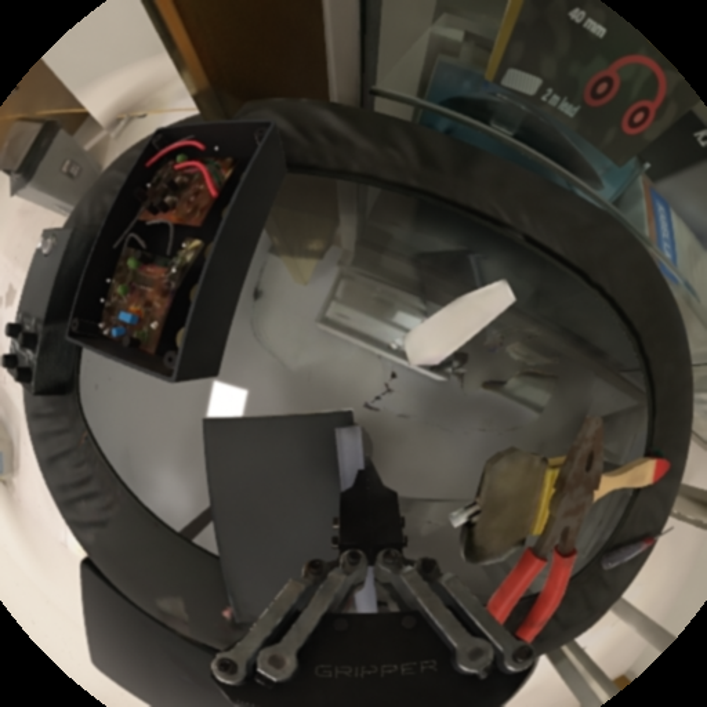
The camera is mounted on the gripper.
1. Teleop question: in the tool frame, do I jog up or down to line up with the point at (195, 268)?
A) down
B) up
B) up
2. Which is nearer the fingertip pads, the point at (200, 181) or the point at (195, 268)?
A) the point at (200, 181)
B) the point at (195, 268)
B) the point at (195, 268)
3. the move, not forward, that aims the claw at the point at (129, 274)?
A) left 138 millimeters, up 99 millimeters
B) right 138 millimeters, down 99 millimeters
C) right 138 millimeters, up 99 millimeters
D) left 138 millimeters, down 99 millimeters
A) left 138 millimeters, up 99 millimeters
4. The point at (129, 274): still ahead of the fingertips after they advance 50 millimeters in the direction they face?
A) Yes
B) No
B) No
